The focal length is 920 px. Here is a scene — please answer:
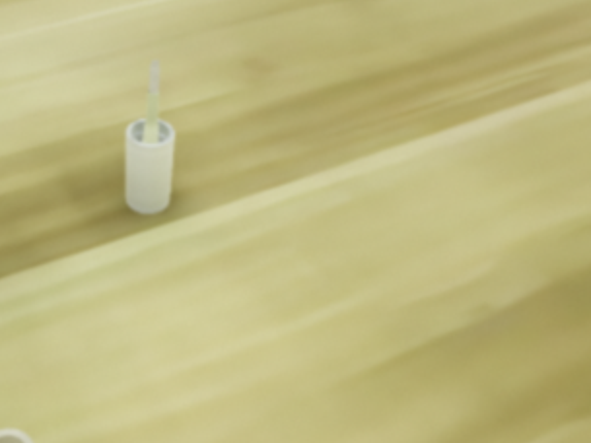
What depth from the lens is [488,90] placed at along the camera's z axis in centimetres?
39.8

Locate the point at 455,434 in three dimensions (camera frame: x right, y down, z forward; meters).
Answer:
(0.042, 0.057, 0.260)

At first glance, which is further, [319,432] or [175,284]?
[175,284]

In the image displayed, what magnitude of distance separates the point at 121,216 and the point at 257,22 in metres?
0.15

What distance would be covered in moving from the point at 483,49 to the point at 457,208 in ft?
0.39

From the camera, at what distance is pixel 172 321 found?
0.905 feet

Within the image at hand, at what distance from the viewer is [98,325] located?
0.27 meters

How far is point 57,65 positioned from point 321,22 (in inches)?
4.97

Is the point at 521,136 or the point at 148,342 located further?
the point at 521,136

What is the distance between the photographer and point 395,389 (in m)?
0.27

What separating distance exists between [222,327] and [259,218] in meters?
0.05

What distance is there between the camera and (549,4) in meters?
0.47

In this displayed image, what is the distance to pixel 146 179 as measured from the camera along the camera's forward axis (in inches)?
11.81

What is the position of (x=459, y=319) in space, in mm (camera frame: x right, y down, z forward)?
(50, 30, 293)

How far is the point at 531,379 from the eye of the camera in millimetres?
279

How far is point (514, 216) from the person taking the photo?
33.5cm

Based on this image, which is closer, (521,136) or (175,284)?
(175,284)
